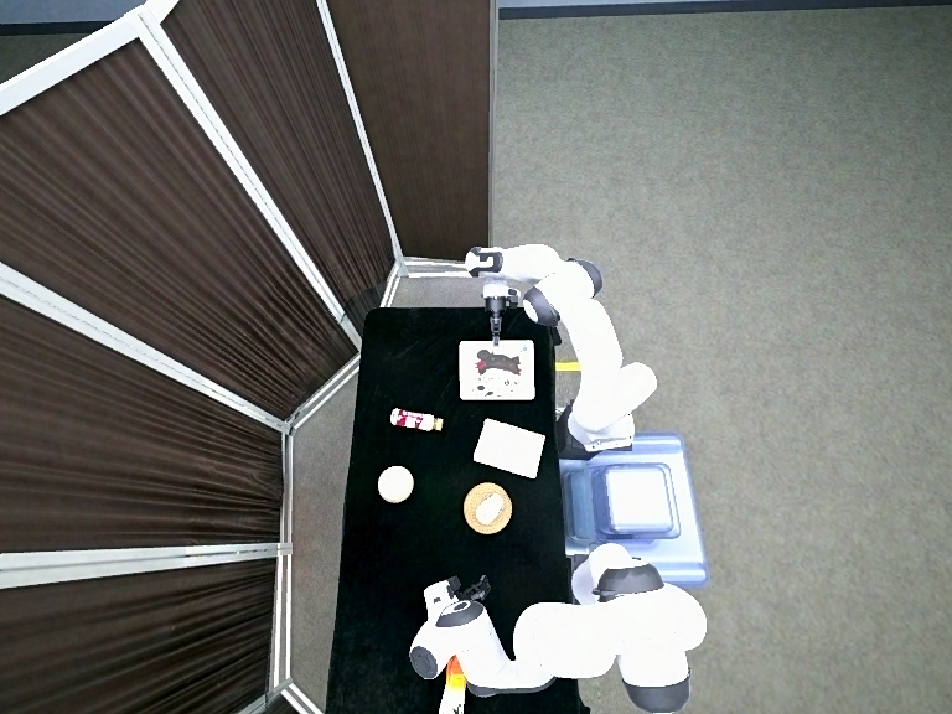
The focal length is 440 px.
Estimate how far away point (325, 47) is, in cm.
137.1
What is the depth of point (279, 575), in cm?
193.6
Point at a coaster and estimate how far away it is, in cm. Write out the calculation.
Position in the image: (469, 508)
Endpoints: (487, 483), (487, 534)
Apparent size = 534 - 483 = 51 px
Actual size: about 15.6 cm
Distance from the camera = focal length * actual size / apparent size = 440 * 15.6 / 51 = 134.6 cm
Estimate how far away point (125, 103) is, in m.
0.887
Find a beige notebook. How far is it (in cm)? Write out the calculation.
Position in the image: (507, 445)
Endpoints: (479, 438), (540, 457)
Apparent size = sqrt((540 - 479)^2 + (457 - 438)^2) = 64 px
Actual size: about 21.4 cm
Distance from the camera = focal length * actual size / apparent size = 440 * 21.4 / 64 = 147.1 cm
